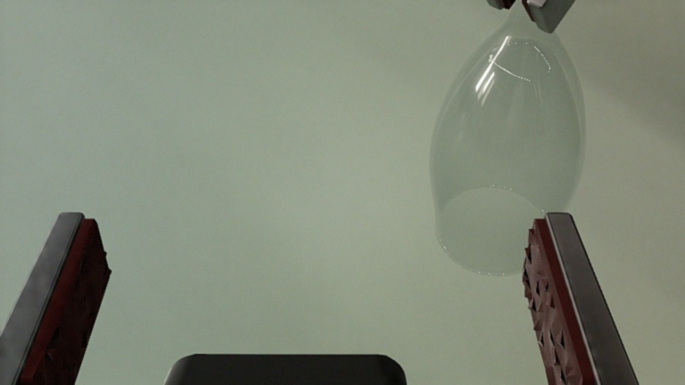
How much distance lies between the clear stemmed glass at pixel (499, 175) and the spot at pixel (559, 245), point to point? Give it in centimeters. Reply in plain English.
The estimated distance from the spot at pixel (559, 245) to the clear stemmed glass at pixel (499, 175) is 11.6 centimetres.

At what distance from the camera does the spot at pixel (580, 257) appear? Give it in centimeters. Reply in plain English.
The distance from the camera to the spot at pixel (580, 257) is 14.2 centimetres.

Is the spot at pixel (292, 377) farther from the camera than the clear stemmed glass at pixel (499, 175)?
No

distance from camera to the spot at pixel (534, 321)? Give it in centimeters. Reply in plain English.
In camera coordinates, the spot at pixel (534, 321) has a depth of 14.9 centimetres.

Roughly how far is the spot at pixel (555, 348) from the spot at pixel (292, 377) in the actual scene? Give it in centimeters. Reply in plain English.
The distance from the spot at pixel (555, 348) to the spot at pixel (292, 377) is 7.8 centimetres.

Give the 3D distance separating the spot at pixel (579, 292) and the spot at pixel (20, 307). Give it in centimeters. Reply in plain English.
The spot at pixel (579, 292) and the spot at pixel (20, 307) are 9.8 centimetres apart.

